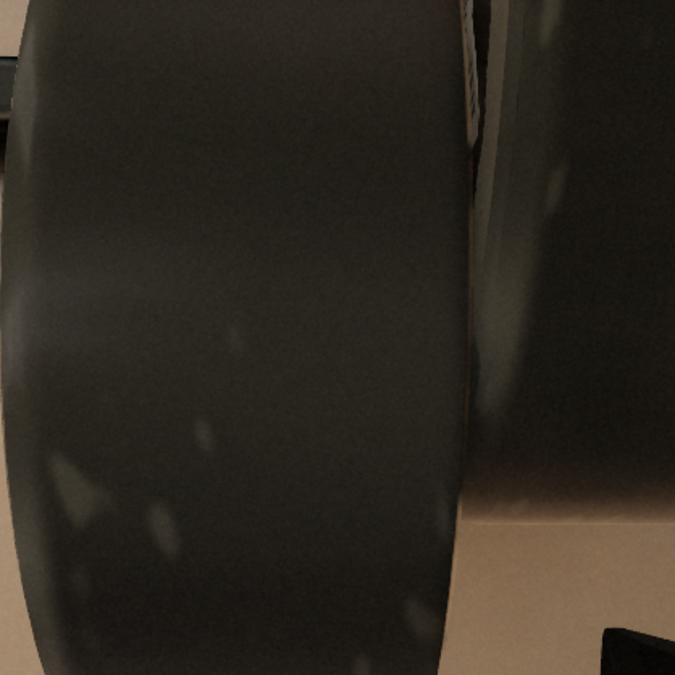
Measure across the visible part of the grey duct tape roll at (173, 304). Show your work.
Actual size ≈ 4.9 cm
Edge pixels: (0, 379), (469, 379)
Size in pixels = 469 - 0 = 469 px
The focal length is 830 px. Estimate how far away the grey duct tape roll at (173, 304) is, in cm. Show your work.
Depth = focal length * actual size / size in pixels = 830 * 4.9 / 469 = 8.7 cm
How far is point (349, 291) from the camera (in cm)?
8.7
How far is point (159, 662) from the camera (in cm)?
9.9
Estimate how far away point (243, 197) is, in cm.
8.6
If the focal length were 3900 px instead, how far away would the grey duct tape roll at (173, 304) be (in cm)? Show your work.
Depth = focal length * actual size / size in pixels = 3900 * 4.9 / 469 = 40.7 cm
